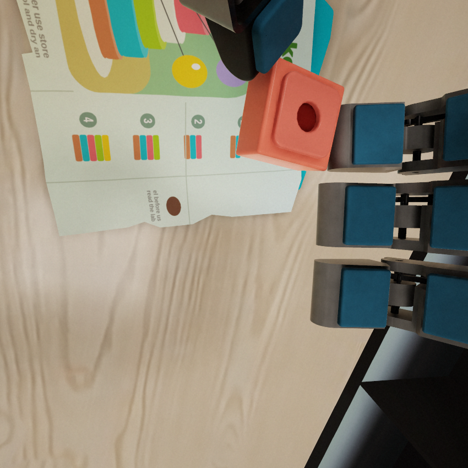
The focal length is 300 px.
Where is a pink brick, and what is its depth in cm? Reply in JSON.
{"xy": [305, 100], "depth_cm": 10.3}
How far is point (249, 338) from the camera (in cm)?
33.8
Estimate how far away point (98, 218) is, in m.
0.231
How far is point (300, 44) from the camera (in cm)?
23.1
